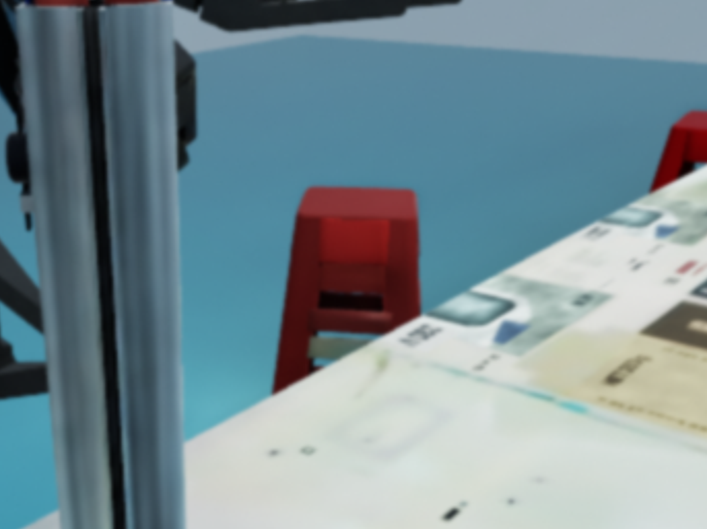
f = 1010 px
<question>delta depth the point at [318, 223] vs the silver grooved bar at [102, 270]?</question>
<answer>1583 millimetres</answer>
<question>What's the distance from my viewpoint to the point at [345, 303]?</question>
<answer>2120 millimetres</answer>
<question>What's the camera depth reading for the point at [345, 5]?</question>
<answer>438 millimetres</answer>
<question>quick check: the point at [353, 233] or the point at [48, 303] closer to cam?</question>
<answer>the point at [48, 303]</answer>
